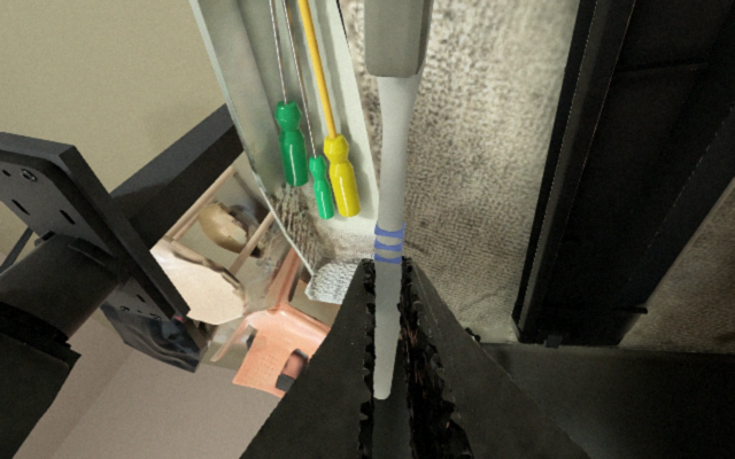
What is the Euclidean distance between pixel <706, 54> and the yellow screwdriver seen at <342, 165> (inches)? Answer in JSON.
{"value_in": 8.7}

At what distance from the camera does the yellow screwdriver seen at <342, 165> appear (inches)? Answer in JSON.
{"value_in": 10.6}

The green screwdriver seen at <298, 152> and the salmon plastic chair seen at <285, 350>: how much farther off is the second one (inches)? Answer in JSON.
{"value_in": 49.2}

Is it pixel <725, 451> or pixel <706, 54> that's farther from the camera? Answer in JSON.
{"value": "pixel <725, 451>"}

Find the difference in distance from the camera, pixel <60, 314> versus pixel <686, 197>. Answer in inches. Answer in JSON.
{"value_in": 4.9}

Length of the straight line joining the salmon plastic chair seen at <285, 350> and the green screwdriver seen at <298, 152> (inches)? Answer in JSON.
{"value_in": 57.3}

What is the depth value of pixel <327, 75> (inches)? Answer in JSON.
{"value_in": 9.3}

